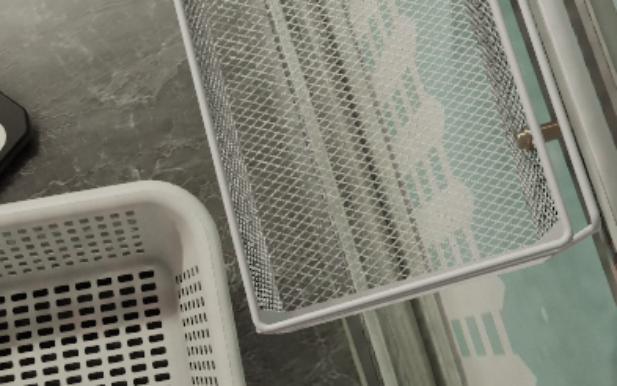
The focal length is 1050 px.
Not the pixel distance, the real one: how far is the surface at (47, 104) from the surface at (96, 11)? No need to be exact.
About 0.09 m

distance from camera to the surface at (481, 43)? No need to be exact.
About 0.48 m

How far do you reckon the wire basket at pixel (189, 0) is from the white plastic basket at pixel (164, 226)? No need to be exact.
About 0.30 m

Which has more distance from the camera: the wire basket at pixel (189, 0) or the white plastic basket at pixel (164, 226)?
The white plastic basket

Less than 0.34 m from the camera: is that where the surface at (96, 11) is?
No

